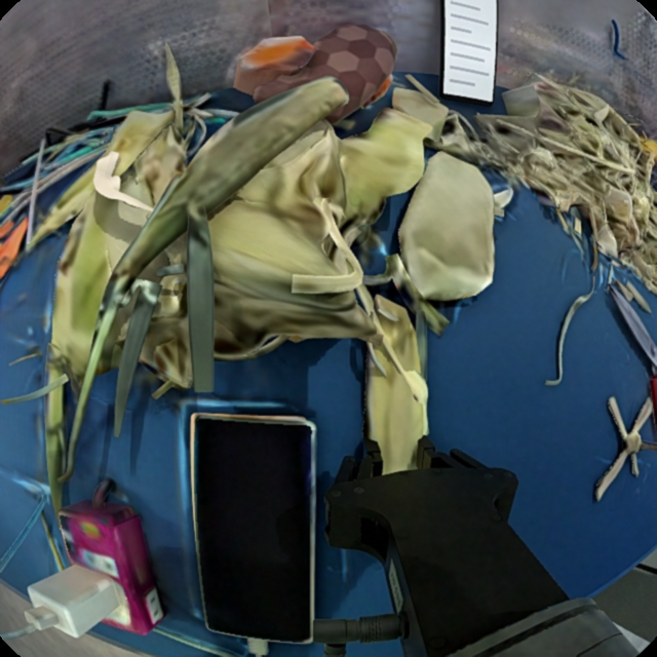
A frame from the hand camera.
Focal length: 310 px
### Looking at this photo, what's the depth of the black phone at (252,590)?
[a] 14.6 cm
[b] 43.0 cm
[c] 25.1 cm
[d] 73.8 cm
a

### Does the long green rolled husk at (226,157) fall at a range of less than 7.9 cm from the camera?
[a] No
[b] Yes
a

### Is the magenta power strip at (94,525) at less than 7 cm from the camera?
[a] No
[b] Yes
a

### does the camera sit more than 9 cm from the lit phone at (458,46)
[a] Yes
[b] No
a

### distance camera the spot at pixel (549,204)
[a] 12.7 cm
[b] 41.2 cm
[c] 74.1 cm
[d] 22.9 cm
d

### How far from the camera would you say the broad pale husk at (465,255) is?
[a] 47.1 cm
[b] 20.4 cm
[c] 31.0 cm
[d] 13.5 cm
b

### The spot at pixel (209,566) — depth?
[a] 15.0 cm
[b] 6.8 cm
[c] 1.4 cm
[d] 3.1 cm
a

